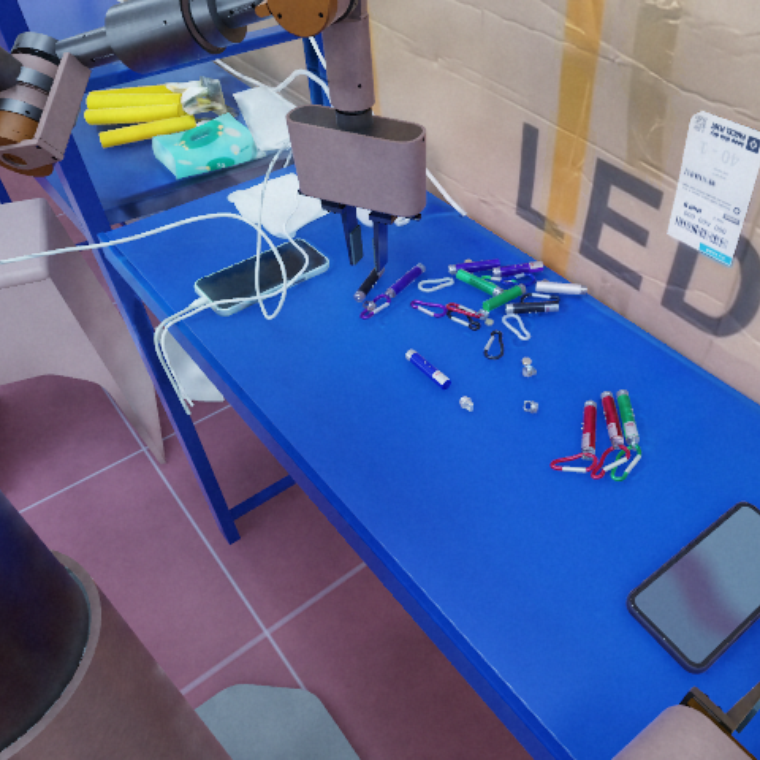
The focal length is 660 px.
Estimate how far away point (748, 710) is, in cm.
36.2
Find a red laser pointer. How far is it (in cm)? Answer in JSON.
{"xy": [589, 440], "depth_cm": 62.6}
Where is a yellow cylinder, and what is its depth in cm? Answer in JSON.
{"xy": [143, 100], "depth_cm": 105.9}
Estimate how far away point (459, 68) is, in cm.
79.7
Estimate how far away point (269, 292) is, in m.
0.777
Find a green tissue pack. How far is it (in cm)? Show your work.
Pixel: (225, 130)
Opposite edges: (161, 161), (249, 132)
Size in pixels = sqrt((249 - 161)^2 + (161 - 132)^2) = 93 px
True size ≈ 13.5 cm
Distance = focal length * true size / size in pixels = 660 * 13.5 / 93 = 95.8 cm
